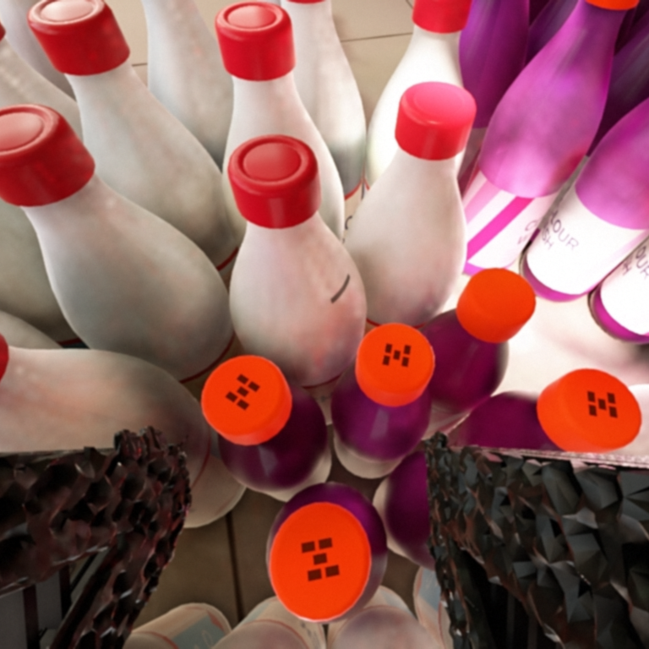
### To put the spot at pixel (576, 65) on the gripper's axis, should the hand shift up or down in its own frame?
Up.

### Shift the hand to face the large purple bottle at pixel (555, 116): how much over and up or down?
5 in to the right; 6 in up.

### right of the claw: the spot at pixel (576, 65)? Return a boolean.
True

